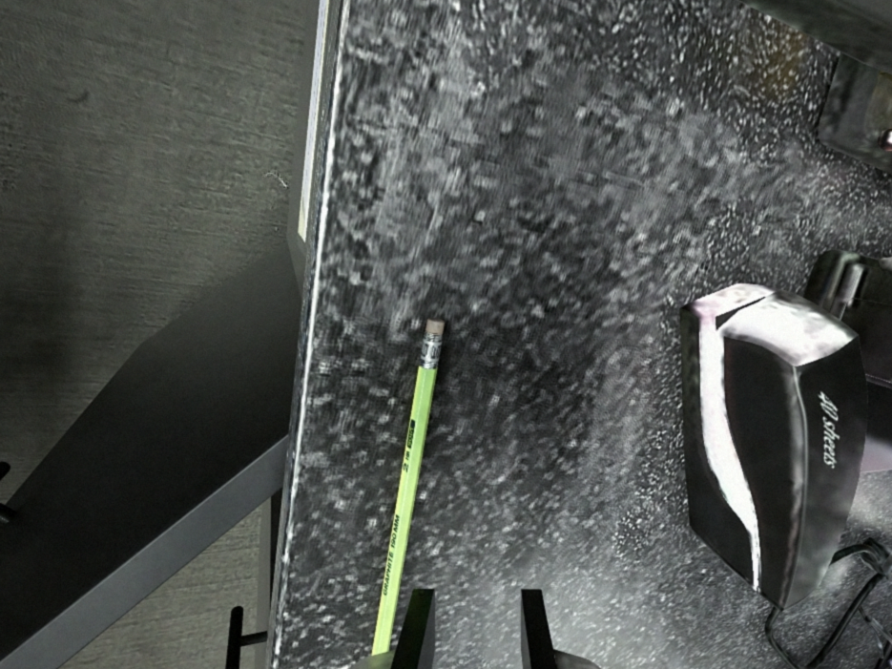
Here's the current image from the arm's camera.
the yellow-green pencil at pixel [401, 523] sideways distance from gripper (centimetres) = 3 left
pixel [113, 428] distance from fingertips (centimetres) = 41
TCP vertical move in camera frame for the yellow-green pencil at pixel [401, 523] = up
camera range to the yellow-green pencil at pixel [401, 523] (centimetres) = 20
pixel [370, 148] horizontal side vs hand = left
pixel [649, 345] lateral side vs the fingertips = right
gripper approach distance pixel [649, 345] (centimetres) = 9
